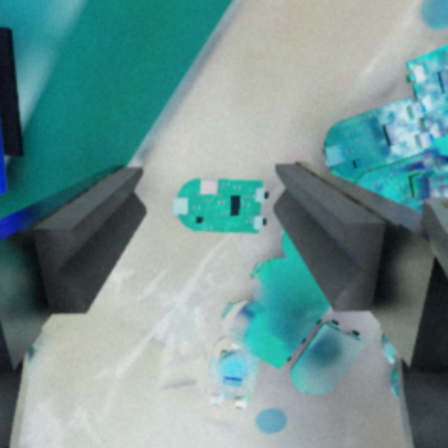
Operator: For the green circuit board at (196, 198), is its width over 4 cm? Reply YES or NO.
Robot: NO.
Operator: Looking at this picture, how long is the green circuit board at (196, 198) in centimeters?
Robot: Approximately 3.9 cm.
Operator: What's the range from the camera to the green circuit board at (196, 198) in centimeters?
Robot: Approximately 12.9 cm.
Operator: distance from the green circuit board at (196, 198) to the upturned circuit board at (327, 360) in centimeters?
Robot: Approximately 10.2 cm.
